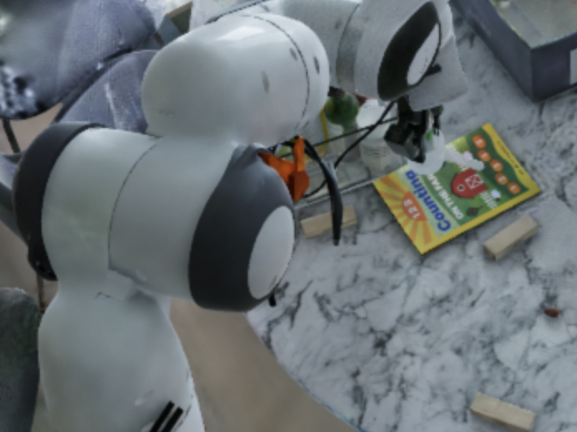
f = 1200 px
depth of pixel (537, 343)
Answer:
1.51 meters
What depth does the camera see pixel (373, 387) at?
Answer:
1.51 meters
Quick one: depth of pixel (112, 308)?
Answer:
0.85 meters
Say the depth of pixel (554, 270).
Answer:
1.56 meters
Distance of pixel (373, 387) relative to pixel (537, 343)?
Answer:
0.21 meters
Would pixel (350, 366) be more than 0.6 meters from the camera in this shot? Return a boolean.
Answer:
True
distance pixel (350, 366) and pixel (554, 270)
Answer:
0.30 meters
